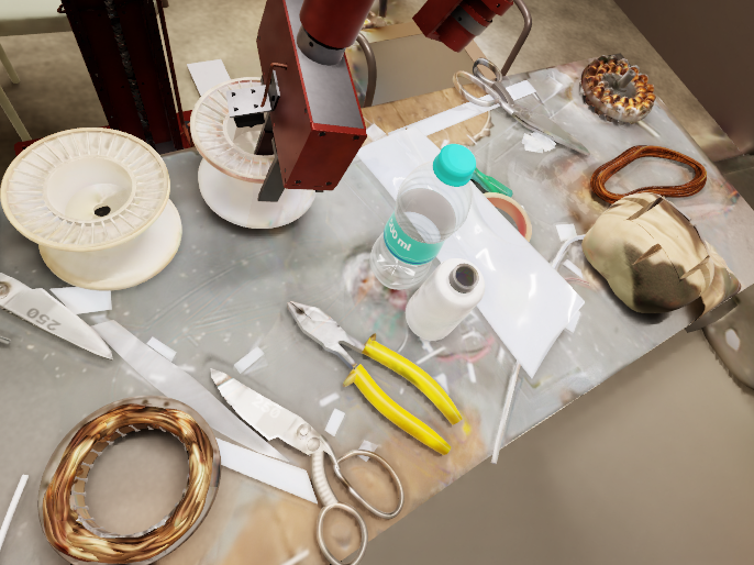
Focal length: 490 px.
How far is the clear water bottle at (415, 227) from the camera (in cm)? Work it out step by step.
Real span ≈ 6.1 cm
Opposite edges: (392, 214), (444, 243)
Apparent span = √((444 − 392)² + (243 − 214)²) = 60 px
Distance from the camera = focal length × real span / apparent span = 490 × 6.1 / 60 = 49.8 cm
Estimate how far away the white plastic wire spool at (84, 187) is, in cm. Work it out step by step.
Real span ≈ 16.3 cm
Opposite edges: (69, 129), (111, 289)
Apparent span = √((111 − 69)² + (289 − 129)²) = 165 px
Distance from the camera = focal length × real span / apparent span = 490 × 16.3 / 165 = 48.4 cm
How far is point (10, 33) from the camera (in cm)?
103.0
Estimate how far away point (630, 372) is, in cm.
186.7
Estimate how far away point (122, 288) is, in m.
0.52
